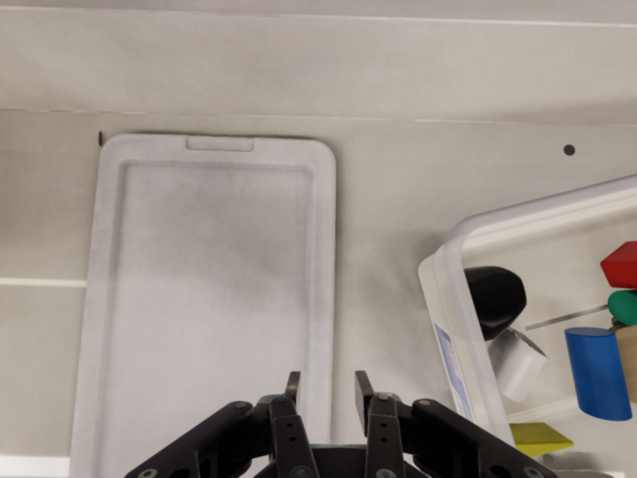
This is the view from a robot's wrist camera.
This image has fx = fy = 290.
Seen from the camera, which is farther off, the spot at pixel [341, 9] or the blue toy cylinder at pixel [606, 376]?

blue toy cylinder at pixel [606, 376]

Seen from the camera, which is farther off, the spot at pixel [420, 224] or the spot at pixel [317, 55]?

spot at pixel [420, 224]

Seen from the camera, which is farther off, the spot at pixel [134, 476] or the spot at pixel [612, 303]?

spot at pixel [612, 303]

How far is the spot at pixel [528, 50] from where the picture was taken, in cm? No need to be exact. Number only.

18

